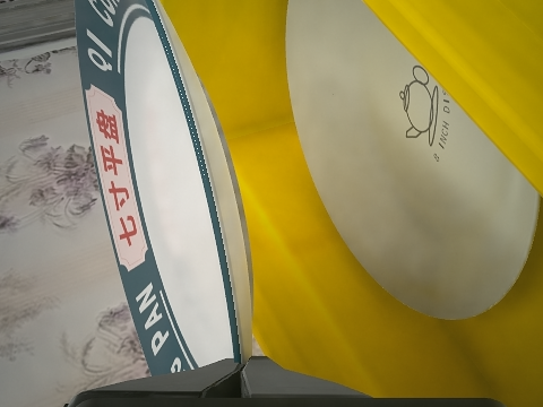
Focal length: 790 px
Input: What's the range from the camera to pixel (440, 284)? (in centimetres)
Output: 38.7 centimetres
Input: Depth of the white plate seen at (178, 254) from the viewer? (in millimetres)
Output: 297 millimetres
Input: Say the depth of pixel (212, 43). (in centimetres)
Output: 44.5 centimetres
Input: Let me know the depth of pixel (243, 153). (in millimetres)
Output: 504 millimetres
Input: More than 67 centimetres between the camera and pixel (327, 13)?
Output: no
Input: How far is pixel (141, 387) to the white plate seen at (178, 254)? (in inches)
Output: 6.4 inches
